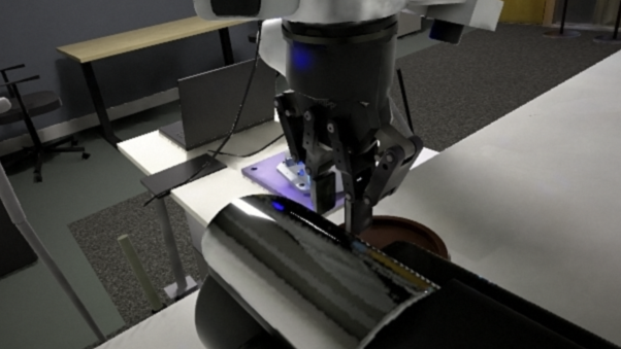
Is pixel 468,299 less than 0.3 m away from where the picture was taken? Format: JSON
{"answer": true}
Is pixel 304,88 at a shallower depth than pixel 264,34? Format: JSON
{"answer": true}
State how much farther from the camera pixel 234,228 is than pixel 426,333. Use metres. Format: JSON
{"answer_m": 0.046}
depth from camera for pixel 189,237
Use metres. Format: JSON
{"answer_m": 2.199}
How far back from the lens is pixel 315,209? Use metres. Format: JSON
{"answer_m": 0.387}
